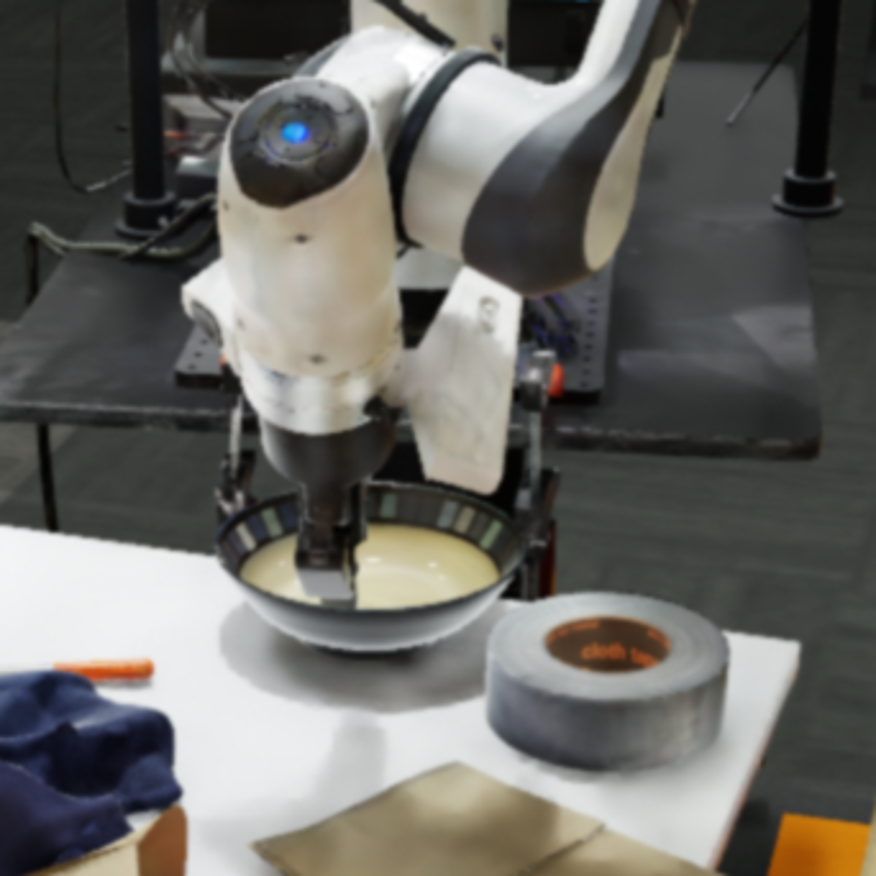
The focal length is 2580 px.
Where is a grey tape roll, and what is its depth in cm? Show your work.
Pixel: (646, 703)
Edge pixels: (487, 677), (726, 687)
Apparent size = sqrt((726 - 487)^2 + (687 - 677)^2) = 239 px
Real size: about 14.2 cm
Distance from the camera = focal length * real size / apparent size = 2580 * 14.2 / 239 = 153.3 cm
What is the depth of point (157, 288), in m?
2.028
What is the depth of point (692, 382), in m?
1.846
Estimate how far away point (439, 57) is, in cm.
130.0
